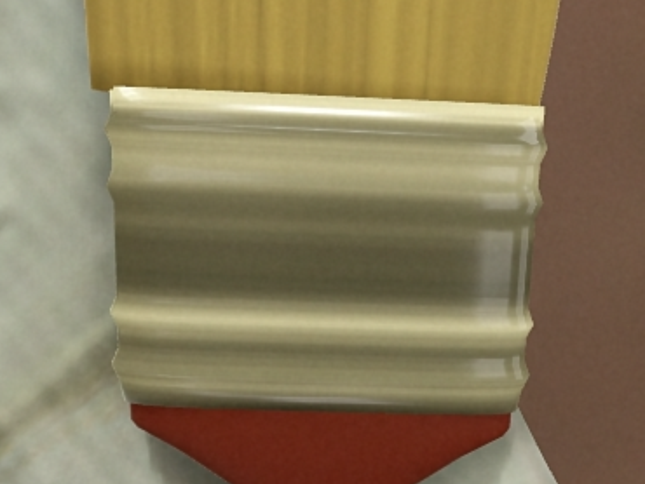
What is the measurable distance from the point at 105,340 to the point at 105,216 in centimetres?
1.8

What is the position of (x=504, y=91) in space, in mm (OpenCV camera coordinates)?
(22, -18, 100)

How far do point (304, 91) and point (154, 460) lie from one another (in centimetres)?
5.9

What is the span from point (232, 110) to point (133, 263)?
0.023 meters

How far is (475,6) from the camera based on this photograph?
0.098 meters

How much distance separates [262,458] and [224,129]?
0.043m

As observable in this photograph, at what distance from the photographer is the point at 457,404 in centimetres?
10.4

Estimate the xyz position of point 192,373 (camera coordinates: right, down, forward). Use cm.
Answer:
(-1.6, 1.7, 10.5)

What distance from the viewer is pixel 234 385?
0.105m

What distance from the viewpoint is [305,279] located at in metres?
0.103

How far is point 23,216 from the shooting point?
11.9 cm

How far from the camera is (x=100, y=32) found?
102 millimetres

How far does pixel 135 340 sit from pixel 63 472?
0.031 meters

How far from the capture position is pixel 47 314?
12.1 cm

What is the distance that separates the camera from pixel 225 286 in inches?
4.08

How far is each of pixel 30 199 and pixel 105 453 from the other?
0.125ft

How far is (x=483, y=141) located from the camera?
0.099 m

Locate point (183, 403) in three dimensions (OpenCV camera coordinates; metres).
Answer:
(-0.018, 0.021, 0.106)
